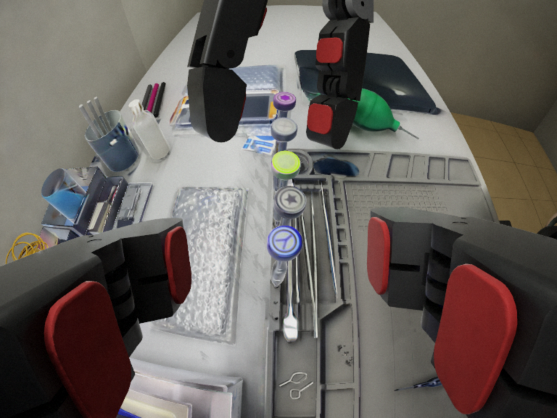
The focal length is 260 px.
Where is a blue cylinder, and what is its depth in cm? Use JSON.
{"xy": [57, 194], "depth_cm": 22.1}
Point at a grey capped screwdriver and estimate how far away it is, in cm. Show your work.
Position in the image: (286, 205)
Edge pixels: (273, 206), (305, 206)
Size in pixels = 305 - 273 = 32 px
True size: about 1.8 cm
Distance from the camera = focal length * true size / size in pixels = 260 * 1.8 / 32 = 14.6 cm
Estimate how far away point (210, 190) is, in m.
0.29
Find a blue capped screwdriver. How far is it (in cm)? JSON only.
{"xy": [288, 243], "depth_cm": 13.7}
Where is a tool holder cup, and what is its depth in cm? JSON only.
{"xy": [119, 153], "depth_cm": 30.7}
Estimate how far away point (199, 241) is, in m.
0.26
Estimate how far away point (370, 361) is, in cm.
20.5
